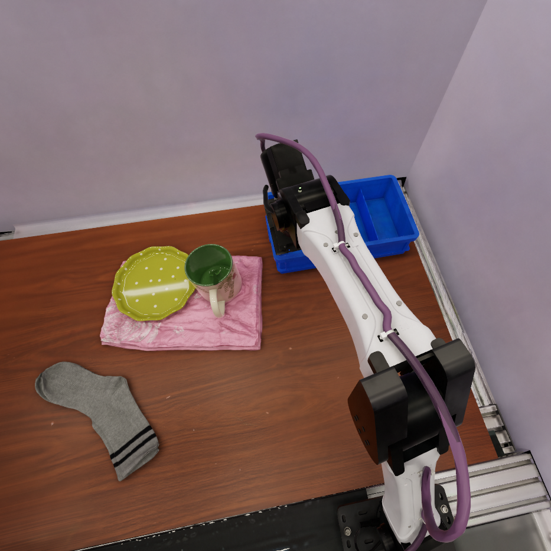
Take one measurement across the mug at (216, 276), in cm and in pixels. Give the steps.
Real size ≈ 14.2 cm
Edge pixels: (196, 248), (232, 298)
Apparent size = √((232 − 196)² + (298 − 248)²) = 62 px
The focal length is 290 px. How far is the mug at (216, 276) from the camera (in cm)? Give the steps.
Distance from the camera = focal length × real size / apparent size = 290 × 14.2 / 62 = 66.4 cm
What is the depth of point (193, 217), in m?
0.805
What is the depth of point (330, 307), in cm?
70.0
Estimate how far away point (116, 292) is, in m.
0.688
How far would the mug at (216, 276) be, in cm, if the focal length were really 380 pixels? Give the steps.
Distance from the camera = focal length × real size / apparent size = 380 × 14.2 / 62 = 87.0 cm
